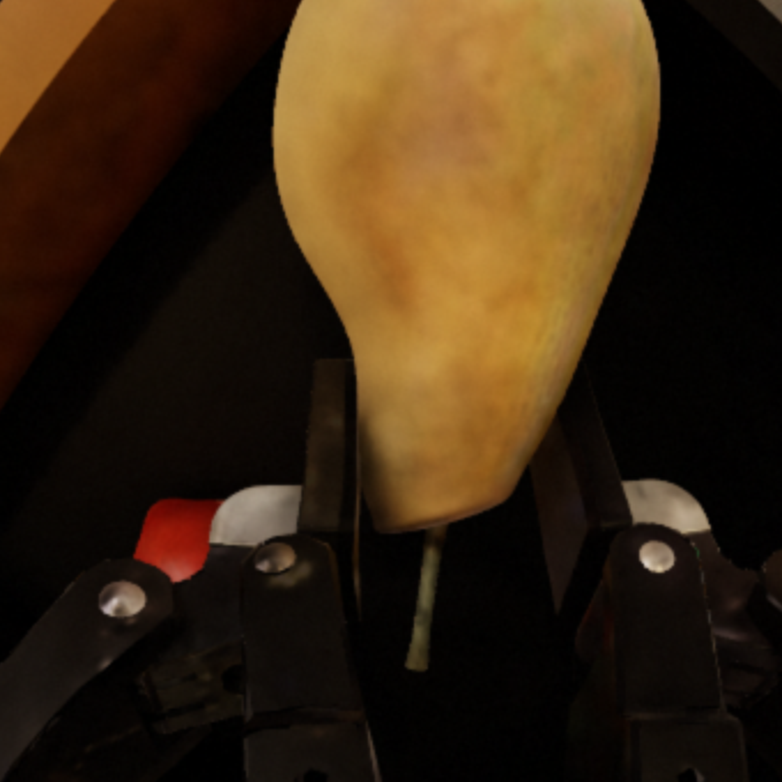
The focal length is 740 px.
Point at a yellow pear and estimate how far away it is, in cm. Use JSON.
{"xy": [541, 136], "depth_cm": 8.8}
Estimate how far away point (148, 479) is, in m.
0.191
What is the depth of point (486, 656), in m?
0.195
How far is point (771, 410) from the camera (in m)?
0.187
